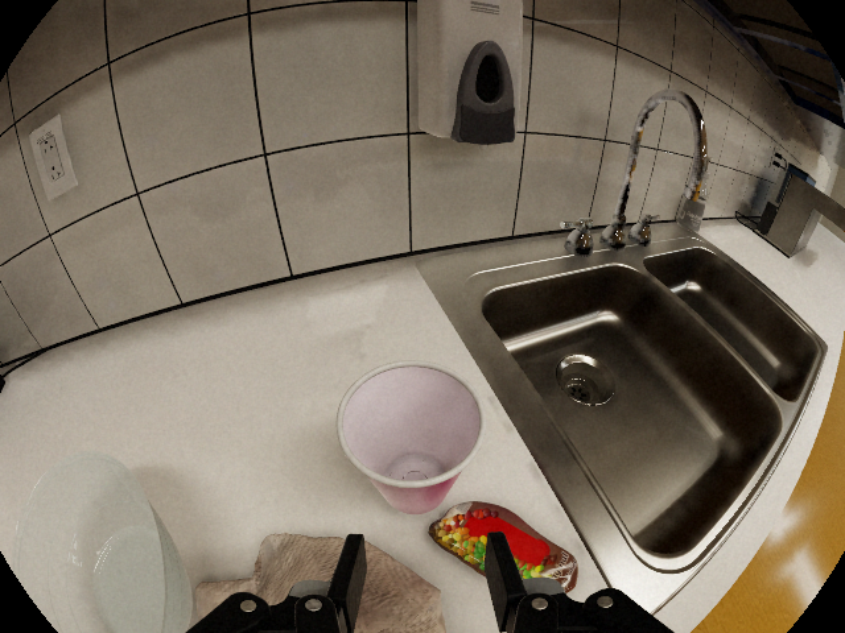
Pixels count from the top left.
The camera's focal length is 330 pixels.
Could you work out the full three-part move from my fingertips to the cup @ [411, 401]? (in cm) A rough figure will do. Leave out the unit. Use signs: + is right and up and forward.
[-1, 3, 13]
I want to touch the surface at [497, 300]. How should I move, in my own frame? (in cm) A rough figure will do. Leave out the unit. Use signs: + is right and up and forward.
[11, 12, 38]
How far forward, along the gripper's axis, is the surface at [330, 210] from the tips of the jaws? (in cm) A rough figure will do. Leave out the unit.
35
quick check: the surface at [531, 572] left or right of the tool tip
right
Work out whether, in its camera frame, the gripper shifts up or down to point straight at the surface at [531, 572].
down
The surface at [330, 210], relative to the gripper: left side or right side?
left
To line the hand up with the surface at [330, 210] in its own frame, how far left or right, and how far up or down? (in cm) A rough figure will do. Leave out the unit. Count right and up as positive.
[-14, 25]
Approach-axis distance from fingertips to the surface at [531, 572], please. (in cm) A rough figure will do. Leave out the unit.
8
